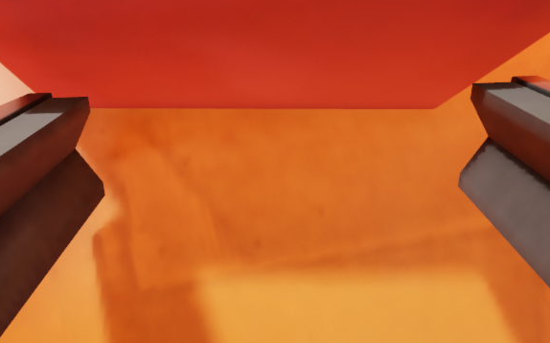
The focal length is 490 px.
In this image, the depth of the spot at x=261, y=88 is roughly 11cm.
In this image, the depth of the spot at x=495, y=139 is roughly 9cm.
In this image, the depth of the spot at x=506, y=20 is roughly 9cm.
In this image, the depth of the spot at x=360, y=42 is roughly 9cm.
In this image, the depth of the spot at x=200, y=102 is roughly 12cm.
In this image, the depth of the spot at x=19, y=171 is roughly 7cm.
